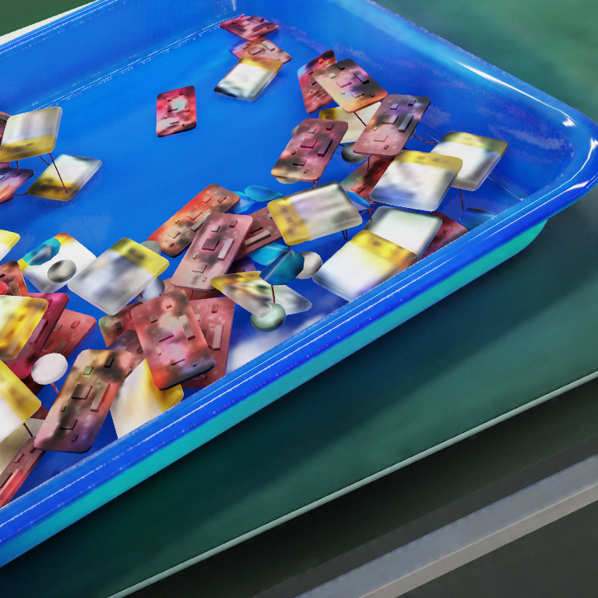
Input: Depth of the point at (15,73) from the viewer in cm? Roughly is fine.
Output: 37
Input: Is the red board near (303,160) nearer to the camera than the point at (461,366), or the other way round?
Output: point at (461,366)
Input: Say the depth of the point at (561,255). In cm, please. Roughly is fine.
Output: 26
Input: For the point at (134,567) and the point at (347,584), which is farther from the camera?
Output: point at (347,584)
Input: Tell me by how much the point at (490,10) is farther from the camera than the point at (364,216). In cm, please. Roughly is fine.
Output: 8
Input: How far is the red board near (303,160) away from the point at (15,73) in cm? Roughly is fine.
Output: 17
